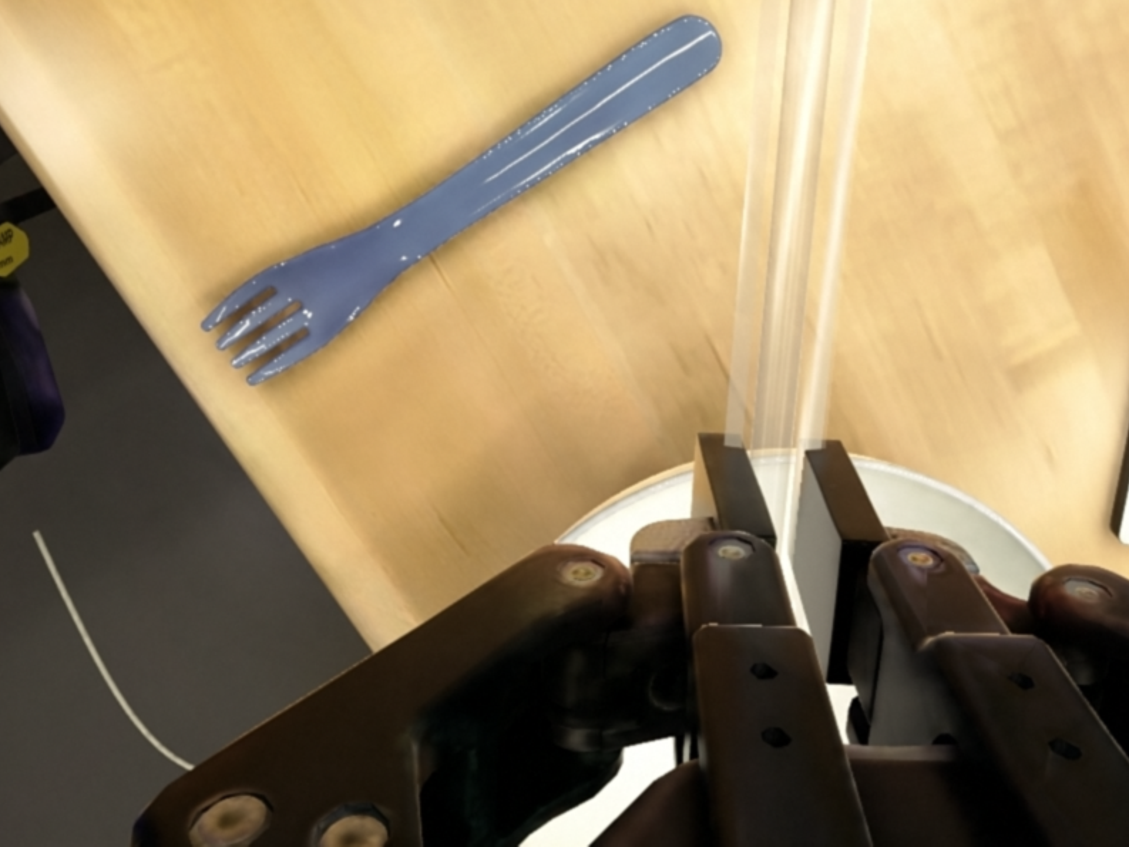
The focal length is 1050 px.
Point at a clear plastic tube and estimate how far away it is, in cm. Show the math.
Position in the image: (793, 241)
Endpoints: (746, 181), (851, 192)
Size in pixels = sqrt((851 - 746)^2 + (192 - 181)^2) = 106 px
True size ≈ 1.6 cm
Distance = focal length * true size / size in pixels = 1050 * 1.6 / 106 = 15.8 cm
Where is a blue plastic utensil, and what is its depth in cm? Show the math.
Position in the image: (365, 258)
Endpoints: (300, 303), (714, 27)
Size in pixels = sqrt((714 - 300)^2 + (303 - 27)^2) = 498 px
True size ≈ 14.8 cm
Distance = focal length * true size / size in pixels = 1050 * 14.8 / 498 = 31.2 cm
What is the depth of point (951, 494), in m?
0.265
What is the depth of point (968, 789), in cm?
9.4
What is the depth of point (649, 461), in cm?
34.2
